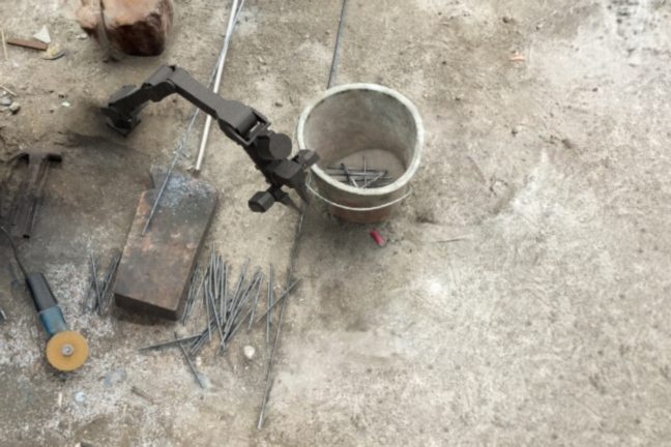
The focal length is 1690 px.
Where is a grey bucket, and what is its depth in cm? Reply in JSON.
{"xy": [378, 126], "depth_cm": 409.6}
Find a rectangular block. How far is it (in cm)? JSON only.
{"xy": [186, 204], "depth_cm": 399.3}
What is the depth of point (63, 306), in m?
3.934
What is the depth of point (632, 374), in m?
3.941
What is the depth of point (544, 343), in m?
3.962
